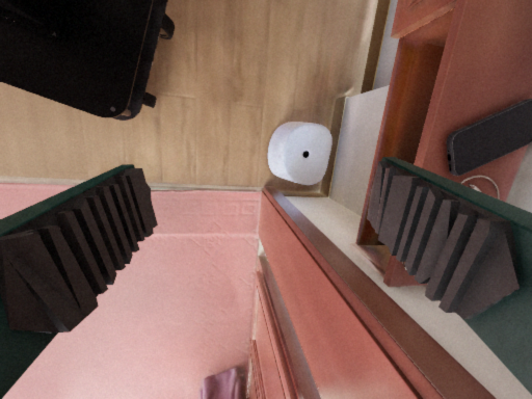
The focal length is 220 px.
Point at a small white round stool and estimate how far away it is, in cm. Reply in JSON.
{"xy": [289, 157], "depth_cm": 90.6}
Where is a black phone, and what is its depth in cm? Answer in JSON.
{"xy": [503, 134], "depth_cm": 37.8}
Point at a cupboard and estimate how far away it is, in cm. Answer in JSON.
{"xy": [268, 344], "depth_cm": 90.9}
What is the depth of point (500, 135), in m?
0.378
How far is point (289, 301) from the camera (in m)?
0.669
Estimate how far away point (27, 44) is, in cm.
53.3
